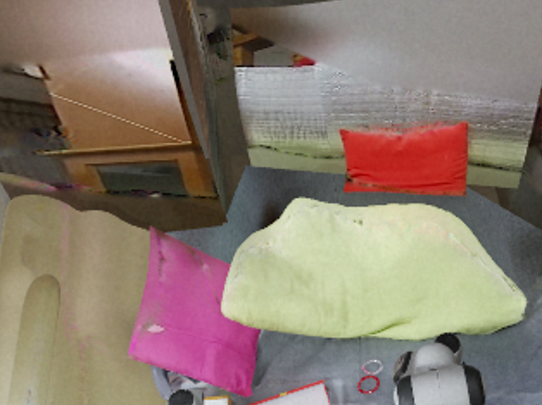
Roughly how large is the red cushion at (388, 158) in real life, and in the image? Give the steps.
True size ≈ 41.4 cm
Endpoints: (345, 158), (467, 158)
Apparent size = 467 − 345 = 122 px
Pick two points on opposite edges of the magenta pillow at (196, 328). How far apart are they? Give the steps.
True size ≈ 37.0 cm
Endpoints: (188, 377), (210, 257)
Apparent size = √((210 − 188)² + (377 − 257)²) = 122 px
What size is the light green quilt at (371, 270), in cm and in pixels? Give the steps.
True size ≈ 87.2 cm
Endpoints: (231, 264), (507, 276)
Apparent size = √((507 − 231)² + (276 − 264)²) = 276 px
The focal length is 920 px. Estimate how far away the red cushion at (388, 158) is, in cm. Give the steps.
Distance = focal length × true size ÷ apparent size = 920 × 41.4 ÷ 122 = 312.2 cm
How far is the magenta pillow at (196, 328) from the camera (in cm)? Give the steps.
Distance = focal length × true size ÷ apparent size = 920 × 37.0 ÷ 122 = 279.0 cm
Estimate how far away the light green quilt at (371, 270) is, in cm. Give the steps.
Distance = focal length × true size ÷ apparent size = 920 × 87.2 ÷ 276 = 290.7 cm
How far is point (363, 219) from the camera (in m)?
3.076
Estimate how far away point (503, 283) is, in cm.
291.8
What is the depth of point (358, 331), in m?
2.902
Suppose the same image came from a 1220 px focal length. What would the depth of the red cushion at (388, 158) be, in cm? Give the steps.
Distance = focal length × true size ÷ apparent size = 1220 × 41.4 ÷ 122 = 414.0 cm
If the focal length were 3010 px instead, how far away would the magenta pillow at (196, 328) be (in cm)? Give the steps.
Distance = focal length × true size ÷ apparent size = 3010 × 37.0 ÷ 122 = 912.9 cm
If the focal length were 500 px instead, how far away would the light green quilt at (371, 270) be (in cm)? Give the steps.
Distance = focal length × true size ÷ apparent size = 500 × 87.2 ÷ 276 = 158.0 cm
